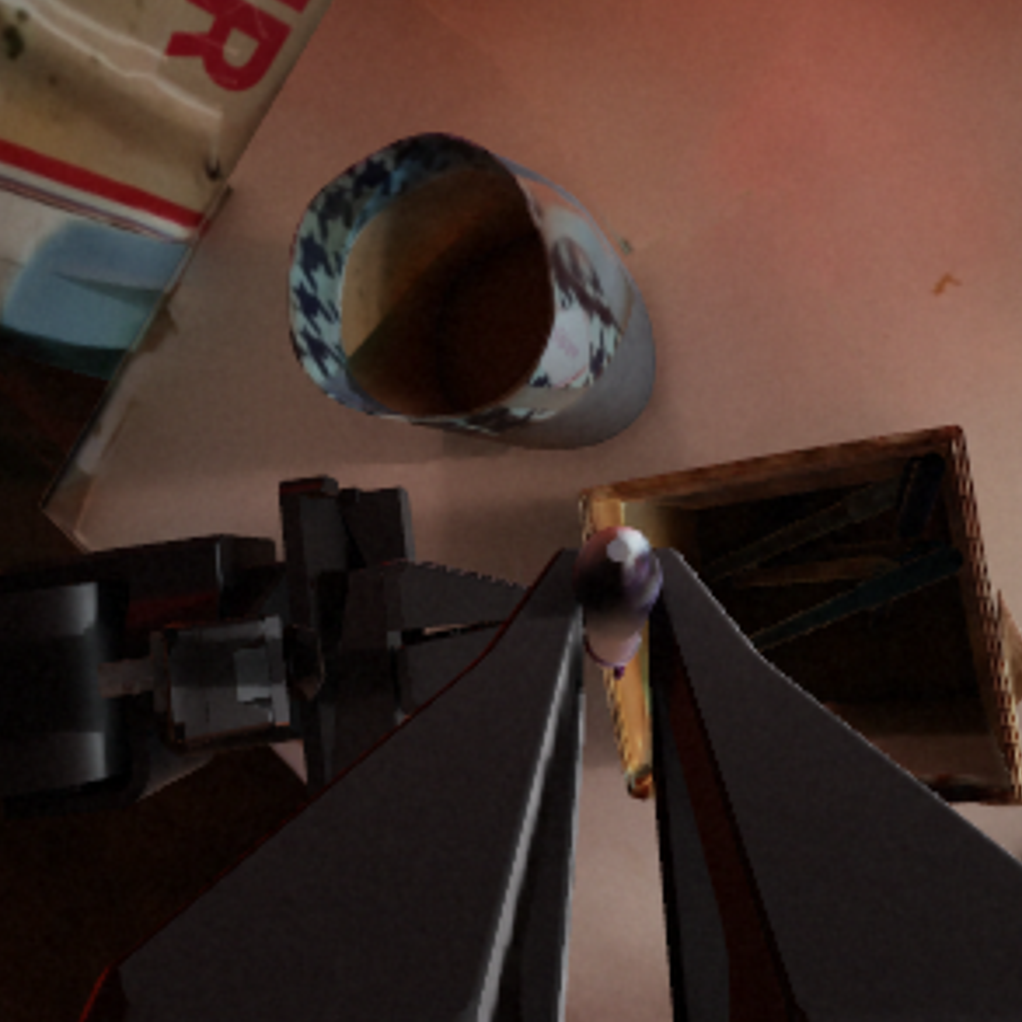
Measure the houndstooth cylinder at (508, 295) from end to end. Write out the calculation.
Physical size ≈ 16.9 cm
Edges: (289, 248), (651, 326)
Apparent size = sqrt((651 - 289)^2 + (326 - 248)^2) = 370 px
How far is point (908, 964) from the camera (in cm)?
4.7
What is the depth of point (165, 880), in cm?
143.7
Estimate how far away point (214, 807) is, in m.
1.420
